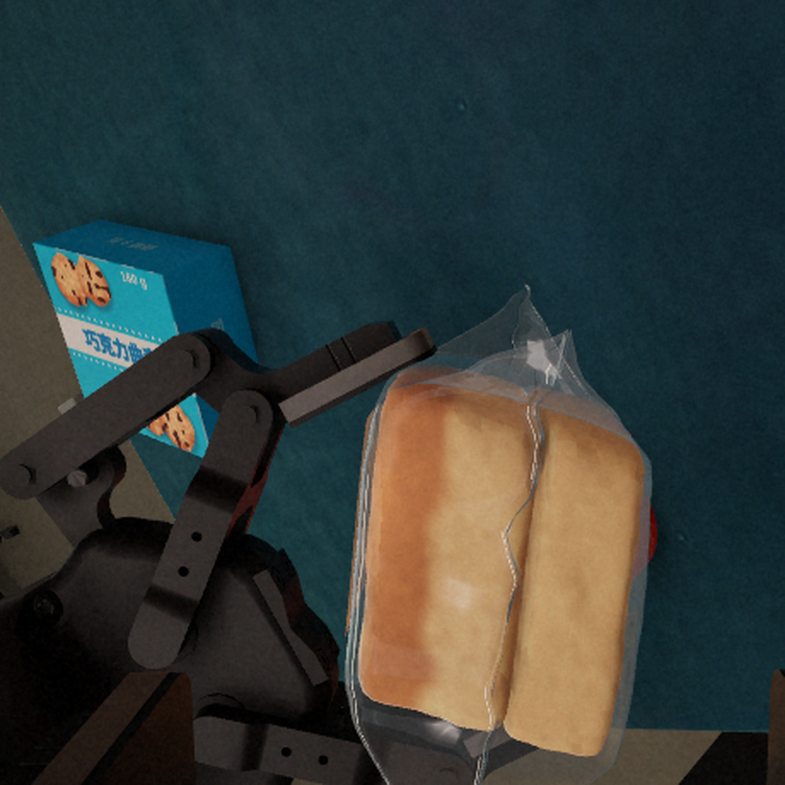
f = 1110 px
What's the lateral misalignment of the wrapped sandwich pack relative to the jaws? Right 0.004 meters.
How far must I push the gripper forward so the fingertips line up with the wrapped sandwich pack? 0.051 meters.
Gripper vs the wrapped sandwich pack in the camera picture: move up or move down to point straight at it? Up.
